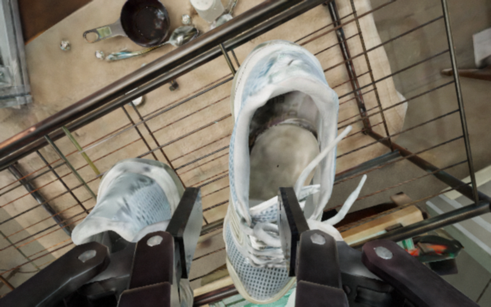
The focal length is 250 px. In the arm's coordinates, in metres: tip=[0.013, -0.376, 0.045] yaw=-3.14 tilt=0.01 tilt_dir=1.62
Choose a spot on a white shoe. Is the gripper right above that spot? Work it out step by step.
White shoe: pixel (334, 219)
Where the gripper would land: (241, 165)
Offset right in the picture ≈ 0.063 m
Offset up in the picture ≈ -0.030 m
Picture right, in the arm's axes = (cos(yaw), sin(yaw)) = (cos(-3.14), sin(-3.14)) = (-1.000, -0.002)
Picture up, in the arm's axes = (-sin(yaw), cos(yaw)) = (0.002, -1.000)
Move = offset right · picture right + offset up · picture up = 0.063 · (-1.000, -0.002) + (-0.030) · (0.002, -1.000) = (-0.063, 0.030) m
Goal = tip + move = (0.013, -0.376) + (-0.063, 0.030) = (-0.050, -0.346) m
Length of the move = √((-0.063)² + 0.030²) = 0.070 m
Lined up (within 0.02 m)? 0.070 ≥ 0.02, so no
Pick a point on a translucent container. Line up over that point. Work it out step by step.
Translucent container: pixel (209, 16)
Where the gripper would land: (241, 165)
Offset right in the picture ≈ -0.060 m
Offset up in the picture ≈ 0.136 m
Picture right, in the arm's axes = (cos(yaw), sin(yaw)) = (cos(-3.14), sin(-3.14)) = (-1.000, -0.002)
Picture up, in the arm's axes = (-sin(yaw), cos(yaw)) = (0.002, -1.000)
Move = offset right · picture right + offset up · picture up = -0.060 · (-1.000, -0.002) + 0.136 · (0.002, -1.000) = (0.060, -0.136) m
Goal = tip + move = (0.013, -0.376) + (0.060, -0.136) = (0.073, -0.512) m
Length of the move = √(0.060² + (-0.136)²) = 0.149 m
Lined up before moving (within 0.02 m)? 0.149 ≥ 0.02, so no
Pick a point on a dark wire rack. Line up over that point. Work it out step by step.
Dark wire rack: pixel (137, 80)
Where the gripper would land: (241, 165)
Offset right in the picture ≈ -0.097 m
Offset up in the picture ≈ 0.050 m
Picture right, in the arm's axes = (cos(yaw), sin(yaw)) = (cos(-3.14), sin(-3.14)) = (-1.000, -0.002)
Picture up, in the arm's axes = (-sin(yaw), cos(yaw)) = (0.002, -1.000)
Move = offset right · picture right + offset up · picture up = -0.097 · (-1.000, -0.002) + 0.050 · (0.002, -1.000) = (0.097, -0.050) m
Goal = tip + move = (0.013, -0.376) + (0.097, -0.050) = (0.110, -0.426) m
Length of the move = √(0.097² + (-0.050)²) = 0.109 m
Lined up before moving (within 0.02 m)? 0.109 ≥ 0.02, so no
